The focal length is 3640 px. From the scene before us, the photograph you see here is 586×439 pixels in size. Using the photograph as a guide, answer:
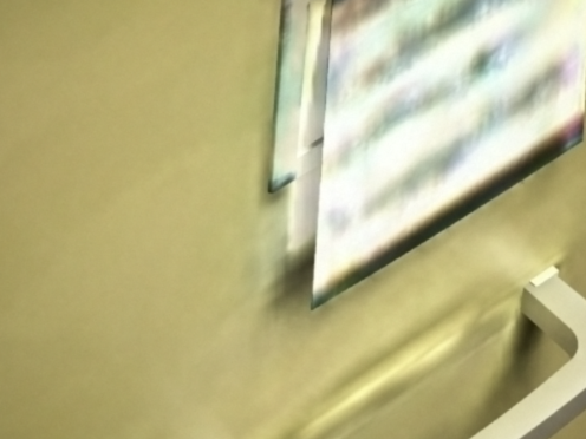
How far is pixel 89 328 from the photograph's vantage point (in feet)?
2.20

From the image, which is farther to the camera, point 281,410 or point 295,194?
point 281,410

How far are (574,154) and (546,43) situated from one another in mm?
55

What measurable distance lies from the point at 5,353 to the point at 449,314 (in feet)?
0.47

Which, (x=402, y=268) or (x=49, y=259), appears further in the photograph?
(x=402, y=268)

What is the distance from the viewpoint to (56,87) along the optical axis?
0.61 meters

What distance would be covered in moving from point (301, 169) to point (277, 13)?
0.05 meters

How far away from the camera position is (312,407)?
0.75m

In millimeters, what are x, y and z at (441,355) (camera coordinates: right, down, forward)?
(32, 29, 780)

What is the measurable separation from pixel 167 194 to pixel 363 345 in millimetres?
103

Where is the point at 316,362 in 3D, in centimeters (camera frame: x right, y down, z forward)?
(0.5, 2.9, 74.2)

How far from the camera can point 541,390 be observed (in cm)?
76.8

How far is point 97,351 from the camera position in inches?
26.65

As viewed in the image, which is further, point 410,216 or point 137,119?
point 410,216

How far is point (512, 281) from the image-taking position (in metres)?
0.78

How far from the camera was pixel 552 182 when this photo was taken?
0.77 meters

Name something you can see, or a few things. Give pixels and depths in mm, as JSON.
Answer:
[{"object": "paper note", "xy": [424, 117], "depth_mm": 701}]

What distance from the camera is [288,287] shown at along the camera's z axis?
2.344ft
